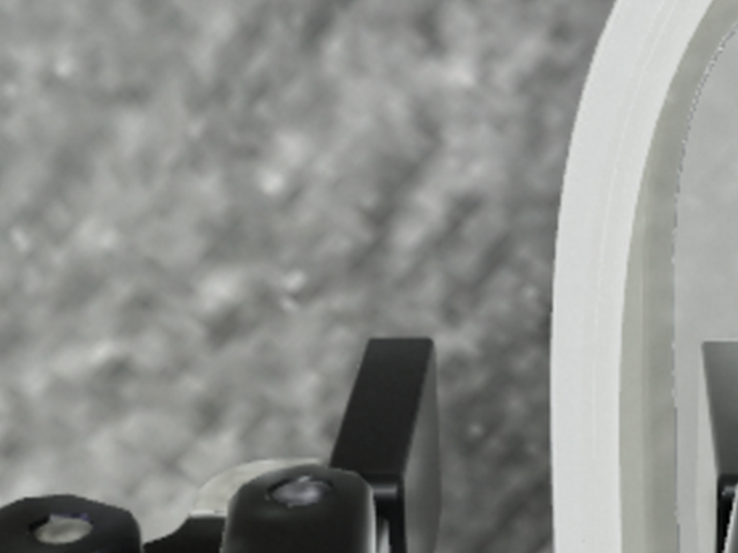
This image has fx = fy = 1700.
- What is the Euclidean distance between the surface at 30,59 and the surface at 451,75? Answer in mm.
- Somewhere around 52 mm.
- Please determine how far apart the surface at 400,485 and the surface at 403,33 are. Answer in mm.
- The distance is about 87 mm.
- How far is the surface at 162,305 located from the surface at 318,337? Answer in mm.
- Just about 20 mm.
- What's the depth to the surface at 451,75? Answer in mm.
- The camera is 222 mm from the surface at 451,75.
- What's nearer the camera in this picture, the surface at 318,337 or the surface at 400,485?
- The surface at 400,485, I think.
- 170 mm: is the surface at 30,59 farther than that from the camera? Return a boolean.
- true
